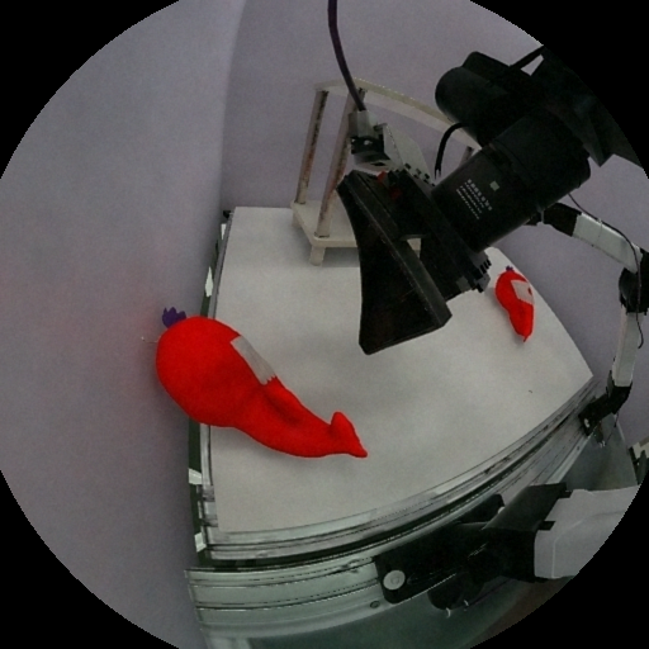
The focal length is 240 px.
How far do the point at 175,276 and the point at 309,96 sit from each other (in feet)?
1.756

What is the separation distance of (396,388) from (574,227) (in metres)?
0.467

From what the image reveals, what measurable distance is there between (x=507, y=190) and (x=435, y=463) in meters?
0.305

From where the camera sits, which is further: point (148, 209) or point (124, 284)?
point (148, 209)

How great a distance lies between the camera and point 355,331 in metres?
0.382

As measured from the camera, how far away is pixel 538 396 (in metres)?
0.366

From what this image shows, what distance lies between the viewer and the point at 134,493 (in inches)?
4.34

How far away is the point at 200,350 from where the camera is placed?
17.1 centimetres

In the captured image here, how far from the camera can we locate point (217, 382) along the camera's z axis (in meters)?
0.175

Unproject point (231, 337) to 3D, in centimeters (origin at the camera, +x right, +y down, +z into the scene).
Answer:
(-7.5, 1.1, 18.7)

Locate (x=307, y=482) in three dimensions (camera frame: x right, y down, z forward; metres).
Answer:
(-0.018, 0.169, 0.225)

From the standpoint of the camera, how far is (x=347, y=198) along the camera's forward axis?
0.132 meters

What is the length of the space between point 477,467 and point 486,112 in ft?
1.349

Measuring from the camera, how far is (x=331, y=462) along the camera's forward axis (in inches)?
9.65

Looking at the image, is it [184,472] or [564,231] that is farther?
[564,231]

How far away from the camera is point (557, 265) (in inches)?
26.01

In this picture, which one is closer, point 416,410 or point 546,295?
point 416,410

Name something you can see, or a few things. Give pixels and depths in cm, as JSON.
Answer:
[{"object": "red stuffed toy", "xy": [217, 364], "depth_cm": 17.3}]
